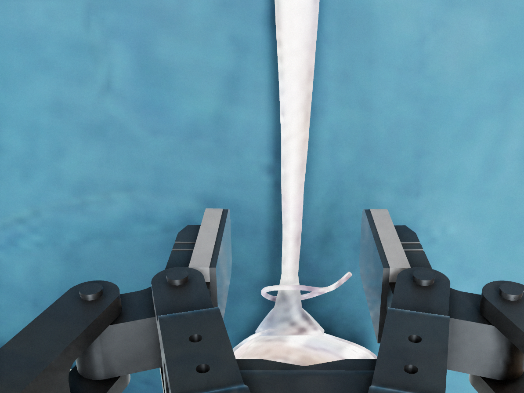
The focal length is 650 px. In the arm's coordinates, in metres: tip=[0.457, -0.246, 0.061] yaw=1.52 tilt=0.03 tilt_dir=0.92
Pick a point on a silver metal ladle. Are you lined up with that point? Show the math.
Silver metal ladle: at (296, 28)
Where the gripper would land: (293, 213)
Gap right in the picture ≈ 0.001 m
Gap up in the picture ≈ 0.057 m
Picture right, in the arm's axes = (cos(yaw), sin(yaw)) = (cos(1.52), sin(1.52)) = (0.051, 0.999)
Picture up, in the arm's axes = (-sin(yaw), cos(yaw)) = (-0.999, 0.051)
Move = gap right × picture right + gap up × picture up = 0.001 × (0.051, 0.999) + 0.057 × (-0.999, 0.051) = (-0.057, 0.004) m
Target = tip + move = (0.457, -0.246) + (-0.057, 0.004) = (0.400, -0.242) m
Length of the move = √((-0.057)² + 0.004²) = 0.057 m
Lined up (within 0.02 m)? 0.057 ≥ 0.02, so no
